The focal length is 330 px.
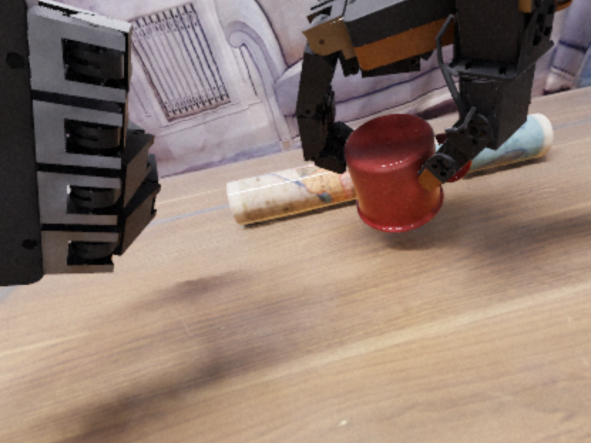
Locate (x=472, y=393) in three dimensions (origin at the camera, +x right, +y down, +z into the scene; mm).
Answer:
(106, 102, 182)

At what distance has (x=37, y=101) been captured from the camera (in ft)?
0.442

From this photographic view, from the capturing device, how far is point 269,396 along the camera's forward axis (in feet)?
0.711

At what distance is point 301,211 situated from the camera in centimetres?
46.4

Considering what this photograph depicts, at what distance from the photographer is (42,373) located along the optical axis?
29.2 cm

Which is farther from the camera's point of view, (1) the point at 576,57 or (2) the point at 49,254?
(1) the point at 576,57

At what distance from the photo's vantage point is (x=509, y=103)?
0.540ft

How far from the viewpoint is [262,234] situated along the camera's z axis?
431mm

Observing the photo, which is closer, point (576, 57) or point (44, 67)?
point (44, 67)

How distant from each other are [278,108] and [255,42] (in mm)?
138

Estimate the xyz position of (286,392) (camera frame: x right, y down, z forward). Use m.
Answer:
(-0.003, 0.112, 0.216)

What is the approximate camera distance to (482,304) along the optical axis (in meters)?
0.239

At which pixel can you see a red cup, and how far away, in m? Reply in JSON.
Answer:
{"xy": [390, 195], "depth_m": 0.282}

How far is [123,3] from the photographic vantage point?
648mm

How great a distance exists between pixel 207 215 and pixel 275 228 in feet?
0.476

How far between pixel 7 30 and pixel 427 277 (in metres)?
0.291

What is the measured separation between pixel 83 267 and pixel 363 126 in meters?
0.246

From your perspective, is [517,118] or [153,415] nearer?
[517,118]
